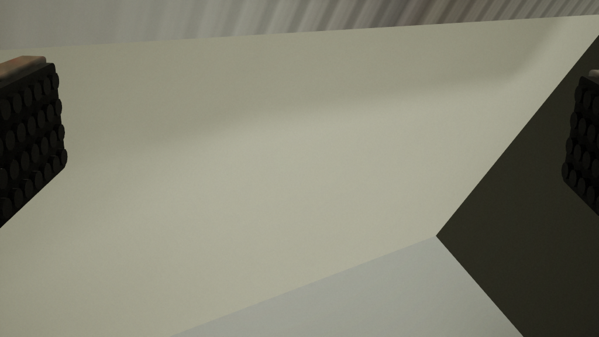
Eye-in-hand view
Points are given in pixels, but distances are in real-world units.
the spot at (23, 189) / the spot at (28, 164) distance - 0.4 cm
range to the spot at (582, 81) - 11.4 cm
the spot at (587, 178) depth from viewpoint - 11.0 cm
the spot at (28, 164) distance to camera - 10.4 cm
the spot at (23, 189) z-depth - 10.3 cm
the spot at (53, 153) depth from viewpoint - 11.6 cm
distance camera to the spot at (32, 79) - 10.7 cm
